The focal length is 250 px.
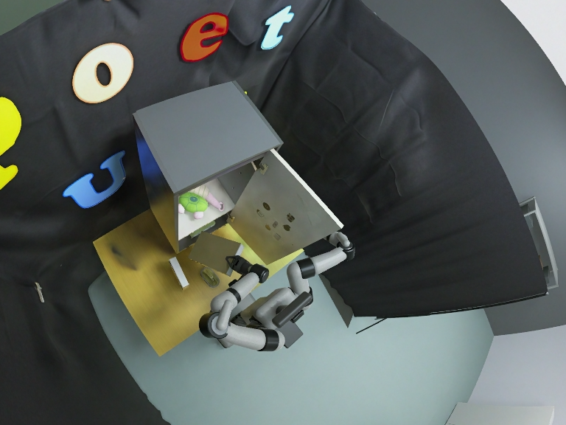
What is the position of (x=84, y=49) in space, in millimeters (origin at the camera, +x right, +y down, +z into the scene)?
(-537, -442, 424)

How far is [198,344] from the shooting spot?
1.914 metres

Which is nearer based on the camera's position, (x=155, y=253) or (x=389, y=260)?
(x=155, y=253)

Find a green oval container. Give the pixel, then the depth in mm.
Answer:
(209, 274), 1426 mm

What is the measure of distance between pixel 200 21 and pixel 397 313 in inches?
98.32

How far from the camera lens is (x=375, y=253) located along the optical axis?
1.891 meters

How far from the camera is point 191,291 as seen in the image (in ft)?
4.593

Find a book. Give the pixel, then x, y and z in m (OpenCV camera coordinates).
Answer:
(211, 257), at (-0.341, 0.212, 1.149)

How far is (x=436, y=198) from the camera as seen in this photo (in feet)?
4.213

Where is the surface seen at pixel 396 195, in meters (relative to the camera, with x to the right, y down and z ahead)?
(0.737, -0.107, 1.511)

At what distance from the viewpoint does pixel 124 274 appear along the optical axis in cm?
126.7

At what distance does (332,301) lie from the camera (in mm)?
2563

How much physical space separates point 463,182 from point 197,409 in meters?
2.646

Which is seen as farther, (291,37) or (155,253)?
(155,253)

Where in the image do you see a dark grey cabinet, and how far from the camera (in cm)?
(211, 144), 71.5 cm

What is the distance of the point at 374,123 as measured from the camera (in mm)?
1394

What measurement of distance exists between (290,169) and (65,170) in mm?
845

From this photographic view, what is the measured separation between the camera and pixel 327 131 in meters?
1.627

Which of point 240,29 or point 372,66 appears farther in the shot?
point 372,66

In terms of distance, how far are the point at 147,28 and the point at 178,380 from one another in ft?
7.837
